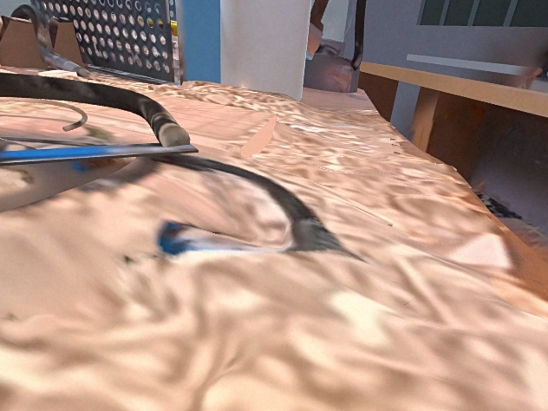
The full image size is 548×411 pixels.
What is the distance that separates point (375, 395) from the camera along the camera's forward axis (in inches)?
3.10

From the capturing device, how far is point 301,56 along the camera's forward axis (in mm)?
463

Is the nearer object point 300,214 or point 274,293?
point 274,293

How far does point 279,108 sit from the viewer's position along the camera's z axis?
40.7 cm

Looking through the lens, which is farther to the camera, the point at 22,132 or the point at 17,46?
the point at 17,46

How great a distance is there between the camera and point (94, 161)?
0.514ft

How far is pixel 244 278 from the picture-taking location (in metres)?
0.12

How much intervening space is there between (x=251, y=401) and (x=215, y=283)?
0.04 m

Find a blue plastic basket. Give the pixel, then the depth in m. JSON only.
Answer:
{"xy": [195, 22], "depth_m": 0.479}

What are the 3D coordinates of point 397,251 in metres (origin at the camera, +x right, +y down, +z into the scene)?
(0.054, 0.020, 0.140)

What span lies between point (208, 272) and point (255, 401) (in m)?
0.05

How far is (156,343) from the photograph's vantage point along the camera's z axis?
9.7cm

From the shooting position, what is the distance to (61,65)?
498 millimetres

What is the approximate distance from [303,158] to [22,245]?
19.1 centimetres

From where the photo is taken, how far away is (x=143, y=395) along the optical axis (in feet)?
0.26

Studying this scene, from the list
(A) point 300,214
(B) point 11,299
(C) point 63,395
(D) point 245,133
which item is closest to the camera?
(C) point 63,395

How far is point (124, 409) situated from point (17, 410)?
18mm

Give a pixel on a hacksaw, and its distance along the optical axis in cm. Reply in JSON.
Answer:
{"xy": [9, 85], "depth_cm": 19.4}

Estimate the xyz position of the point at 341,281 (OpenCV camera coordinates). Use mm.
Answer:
(25, 27, 119)
